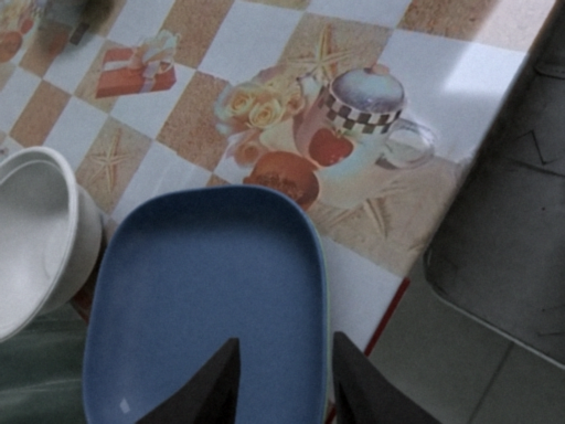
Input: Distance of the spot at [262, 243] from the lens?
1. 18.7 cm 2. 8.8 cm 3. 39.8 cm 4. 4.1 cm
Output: 1. 18.7 cm
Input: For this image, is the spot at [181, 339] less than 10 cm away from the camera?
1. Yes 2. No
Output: 2. No
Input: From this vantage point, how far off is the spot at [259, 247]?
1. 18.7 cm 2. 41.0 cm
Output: 1. 18.7 cm
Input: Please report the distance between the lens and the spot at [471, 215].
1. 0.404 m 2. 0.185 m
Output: 1. 0.404 m
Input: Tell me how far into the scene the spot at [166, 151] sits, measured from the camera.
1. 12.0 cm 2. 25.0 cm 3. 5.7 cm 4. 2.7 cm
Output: 2. 25.0 cm
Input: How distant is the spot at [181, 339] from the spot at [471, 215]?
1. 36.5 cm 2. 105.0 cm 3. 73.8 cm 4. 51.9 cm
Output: 1. 36.5 cm
